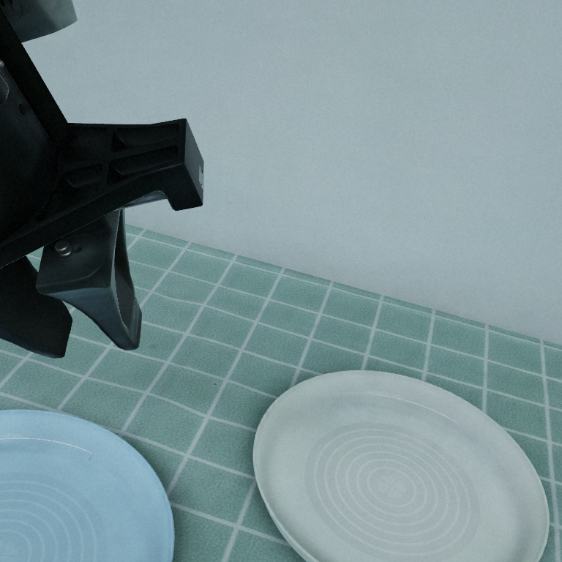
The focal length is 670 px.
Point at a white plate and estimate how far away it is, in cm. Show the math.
Position in the image: (376, 475)
Edges: (260, 421), (539, 561)
Apparent span = √((539 − 260)² + (561 − 421)²) = 312 px
Physical span ≈ 18.4 cm
Depth = focal length × physical span / apparent span = 670 × 18.4 / 312 = 39.5 cm
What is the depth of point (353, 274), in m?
0.61
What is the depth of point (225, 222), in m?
0.62
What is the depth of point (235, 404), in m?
0.48
